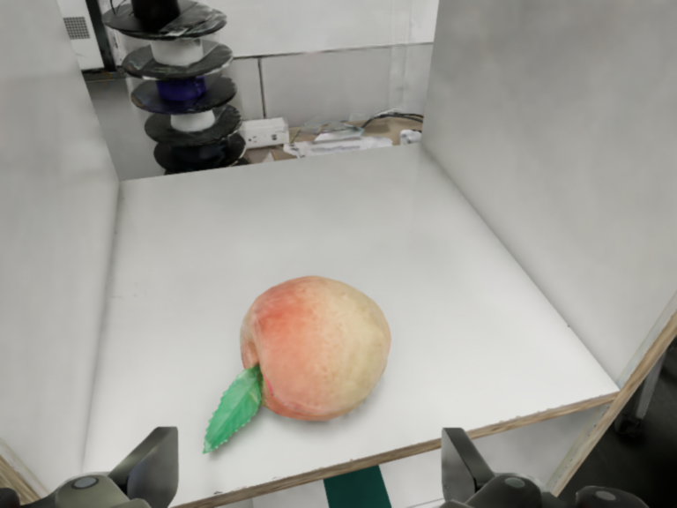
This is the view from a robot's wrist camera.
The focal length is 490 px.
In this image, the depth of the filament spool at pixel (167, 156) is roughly 105 centimetres.
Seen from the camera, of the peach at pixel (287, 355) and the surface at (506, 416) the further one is the surface at (506, 416).
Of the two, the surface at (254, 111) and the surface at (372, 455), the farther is the surface at (254, 111).
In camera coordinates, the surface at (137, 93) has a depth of 97 centimetres.
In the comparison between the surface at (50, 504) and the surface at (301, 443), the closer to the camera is the surface at (50, 504).
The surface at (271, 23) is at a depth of 114 centimetres.
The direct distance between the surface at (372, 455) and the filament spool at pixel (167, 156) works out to 95 centimetres.
